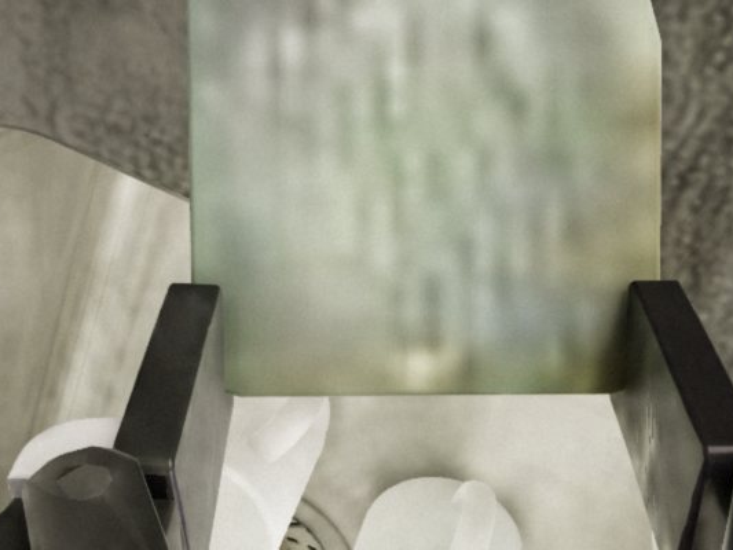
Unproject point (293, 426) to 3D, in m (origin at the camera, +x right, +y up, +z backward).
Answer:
(-0.027, -0.056, -0.342)

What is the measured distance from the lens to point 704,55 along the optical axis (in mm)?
183

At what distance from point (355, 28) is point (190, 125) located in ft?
0.089

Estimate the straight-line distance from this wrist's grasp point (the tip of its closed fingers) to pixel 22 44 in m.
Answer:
0.129

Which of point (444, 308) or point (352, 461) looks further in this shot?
point (352, 461)

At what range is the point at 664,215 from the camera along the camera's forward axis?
19.8 cm

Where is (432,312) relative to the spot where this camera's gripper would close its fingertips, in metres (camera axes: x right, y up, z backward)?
(0.001, 0.003, 0.009)

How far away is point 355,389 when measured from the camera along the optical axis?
133 millimetres

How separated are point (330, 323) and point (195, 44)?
0.044 meters

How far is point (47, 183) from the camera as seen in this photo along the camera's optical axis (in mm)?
328

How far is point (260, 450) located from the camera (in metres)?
0.345

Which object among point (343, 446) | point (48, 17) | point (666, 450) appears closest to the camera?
point (666, 450)

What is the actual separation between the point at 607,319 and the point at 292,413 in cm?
22.4

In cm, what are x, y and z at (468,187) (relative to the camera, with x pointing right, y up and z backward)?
(1.4, 1.2, -13.2)

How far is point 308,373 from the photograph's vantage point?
0.133m

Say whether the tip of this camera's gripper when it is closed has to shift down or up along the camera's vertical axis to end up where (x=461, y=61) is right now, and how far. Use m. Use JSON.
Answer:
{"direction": "up", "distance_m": 0.038}

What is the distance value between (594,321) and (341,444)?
30.9 centimetres

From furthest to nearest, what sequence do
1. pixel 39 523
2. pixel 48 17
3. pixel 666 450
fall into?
pixel 48 17 → pixel 666 450 → pixel 39 523

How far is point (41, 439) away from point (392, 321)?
0.050 meters

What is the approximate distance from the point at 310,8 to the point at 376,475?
32.9cm

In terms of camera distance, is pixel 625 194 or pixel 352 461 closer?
pixel 625 194

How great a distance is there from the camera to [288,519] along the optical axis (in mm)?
357

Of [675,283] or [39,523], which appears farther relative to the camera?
[675,283]

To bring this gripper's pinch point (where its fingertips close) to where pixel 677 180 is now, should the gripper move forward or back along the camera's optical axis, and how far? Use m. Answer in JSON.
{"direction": "forward", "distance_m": 0.054}

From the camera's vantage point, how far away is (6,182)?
29.8 cm

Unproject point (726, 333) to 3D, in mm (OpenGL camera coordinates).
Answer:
(80, -13, -207)

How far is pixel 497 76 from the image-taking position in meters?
0.131
